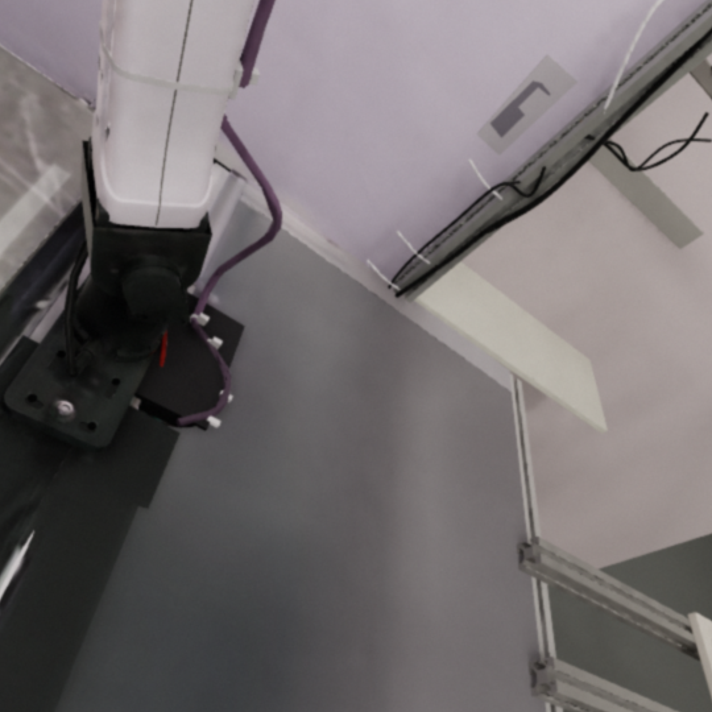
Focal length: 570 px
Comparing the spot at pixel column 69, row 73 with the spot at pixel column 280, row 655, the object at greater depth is the spot at pixel column 69, row 73.
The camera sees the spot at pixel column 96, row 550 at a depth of 35.6cm.
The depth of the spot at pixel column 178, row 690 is 34.4cm.
